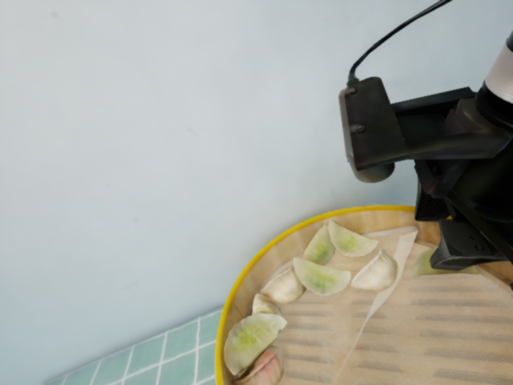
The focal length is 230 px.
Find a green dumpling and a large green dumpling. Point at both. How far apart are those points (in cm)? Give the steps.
Green dumpling: at (328, 285), depth ≈ 24.1 cm
Large green dumpling: at (238, 350), depth ≈ 19.5 cm
Difference in the image plane ≈ 9.6 cm
Depth difference = 24.1 - 19.5 = 4.6 cm
Distance = sqrt(difference in the image plane^2 + depth difference^2) = sqrt(9.6^2 + 4.6^2) = 10.6 cm
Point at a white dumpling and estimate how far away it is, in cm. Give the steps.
Location: (280, 293)
Opposite edges: (270, 298), (299, 279)
Size in the image = sqrt((299 - 270)^2 + (298 - 279)^2) = 35 px
Actual size ≈ 4.0 cm
Distance from the camera = focal length * actual size / size in the image = 230 * 4.0 / 35 = 26.3 cm
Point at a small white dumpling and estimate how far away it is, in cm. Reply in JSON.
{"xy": [259, 303], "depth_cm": 23.5}
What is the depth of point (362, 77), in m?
0.26
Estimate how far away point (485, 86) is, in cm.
11.5
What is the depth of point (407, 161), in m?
0.31
